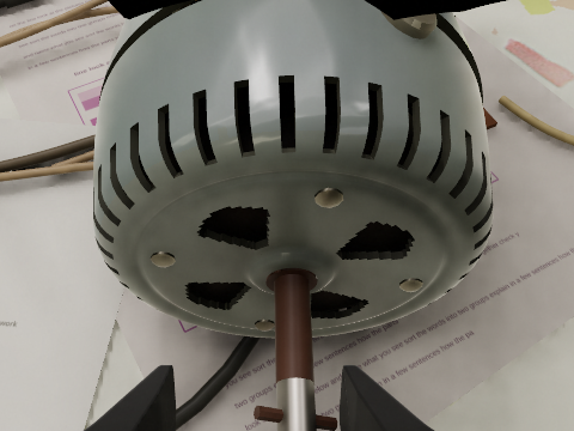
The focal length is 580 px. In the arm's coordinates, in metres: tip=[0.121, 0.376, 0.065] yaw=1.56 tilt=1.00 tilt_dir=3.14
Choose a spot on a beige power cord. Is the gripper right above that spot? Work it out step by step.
Beige power cord: at (10, 41)
Spot straight below the gripper: below the picture
Error right in the picture ≈ -0.103 m
Error up in the picture ≈ 0.157 m
Picture right, in the arm's axes = (cos(yaw), sin(yaw)) = (cos(1.56), sin(1.56)) = (0.011, 1.000)
Picture up, in the arm's axes = (-sin(yaw), cos(yaw)) = (-1.000, 0.011)
Move = error right × picture right + error up × picture up = -0.103 × (0.011, 1.000) + 0.157 × (-1.000, 0.011) = (-0.158, -0.101) m
Target = tip + move = (0.121, 0.376) + (-0.158, -0.101) = (-0.037, 0.275) m
Length of the move = √((-0.158)² + (-0.101)²) = 0.188 m
Lined up (within 0.02 m)? 0.188 ≥ 0.02, so no
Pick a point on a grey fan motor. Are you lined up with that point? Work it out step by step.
Grey fan motor: at (384, 199)
Spot straight below the gripper: below the picture
Error right in the picture ≈ 0.026 m
Error up in the picture ≈ 0.028 m
Picture right, in the arm's axes = (cos(yaw), sin(yaw)) = (cos(1.56), sin(1.56)) = (0.011, 1.000)
Picture up, in the arm's axes = (-sin(yaw), cos(yaw)) = (-1.000, 0.011)
Move = error right × picture right + error up × picture up = 0.026 × (0.011, 1.000) + 0.028 × (-1.000, 0.011) = (-0.028, 0.026) m
Target = tip + move = (0.121, 0.376) + (-0.028, 0.026) = (0.093, 0.402) m
Length of the move = √((-0.028)² + 0.026²) = 0.038 m
Lined up (within 0.02 m)? 0.038 ≥ 0.02, so no
